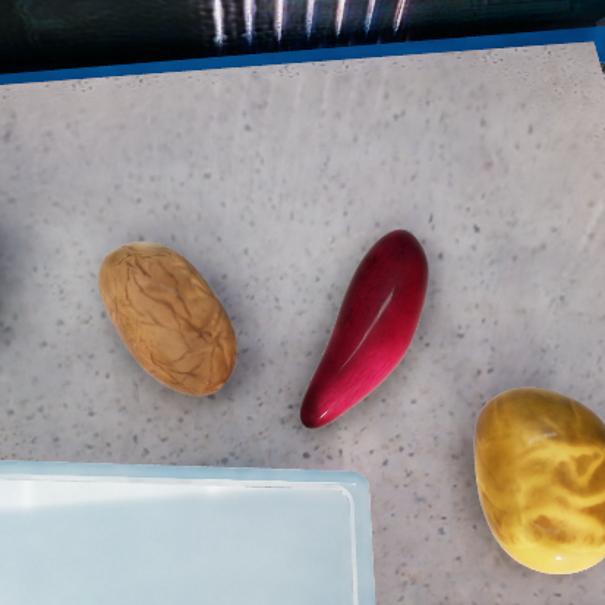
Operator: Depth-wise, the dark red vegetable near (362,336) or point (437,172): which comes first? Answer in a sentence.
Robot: The dark red vegetable near (362,336) and point (437,172) differ in depth, and the closer of them is the dark red vegetable near (362,336).
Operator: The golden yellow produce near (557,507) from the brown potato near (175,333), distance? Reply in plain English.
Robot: Straight-line distance, the golden yellow produce near (557,507) to the brown potato near (175,333): 0.186 m.
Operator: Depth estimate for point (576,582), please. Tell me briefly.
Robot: The distance from the camera to point (576,582) is 0.320 m.
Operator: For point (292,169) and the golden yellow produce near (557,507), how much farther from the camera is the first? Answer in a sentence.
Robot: Relative to the golden yellow produce near (557,507), point (292,169) is further back by 0.116 m.
